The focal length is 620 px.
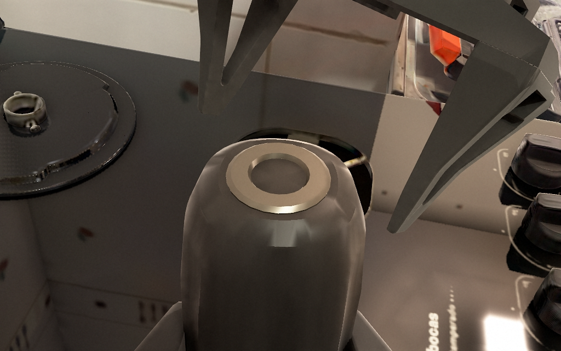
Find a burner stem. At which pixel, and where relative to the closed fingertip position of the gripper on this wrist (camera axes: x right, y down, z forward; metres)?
[29, 104], offset (-0.190, -0.082, 0.363)

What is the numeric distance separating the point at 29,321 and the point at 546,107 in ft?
0.941

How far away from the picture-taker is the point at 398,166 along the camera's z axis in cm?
47.6

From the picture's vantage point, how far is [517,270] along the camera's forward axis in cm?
40.8

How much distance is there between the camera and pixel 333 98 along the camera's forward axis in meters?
0.536

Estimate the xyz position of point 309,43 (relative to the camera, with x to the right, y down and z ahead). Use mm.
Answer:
(31, -142, 663)

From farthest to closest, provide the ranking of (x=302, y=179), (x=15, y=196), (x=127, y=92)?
(x=127, y=92) → (x=15, y=196) → (x=302, y=179)

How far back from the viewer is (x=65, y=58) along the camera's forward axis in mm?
544

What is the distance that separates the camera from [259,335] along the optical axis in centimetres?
8.0

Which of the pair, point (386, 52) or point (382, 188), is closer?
point (382, 188)

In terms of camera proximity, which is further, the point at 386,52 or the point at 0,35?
the point at 386,52

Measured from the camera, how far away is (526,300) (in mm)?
389

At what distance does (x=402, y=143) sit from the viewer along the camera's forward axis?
19.57 inches

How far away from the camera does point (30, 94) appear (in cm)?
46.9

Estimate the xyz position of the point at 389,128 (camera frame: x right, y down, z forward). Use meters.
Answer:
(0.090, -0.039, 0.511)

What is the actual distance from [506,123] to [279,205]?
18.8 cm

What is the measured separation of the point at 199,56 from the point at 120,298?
39.0 cm

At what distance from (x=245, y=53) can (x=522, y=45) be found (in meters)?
0.133
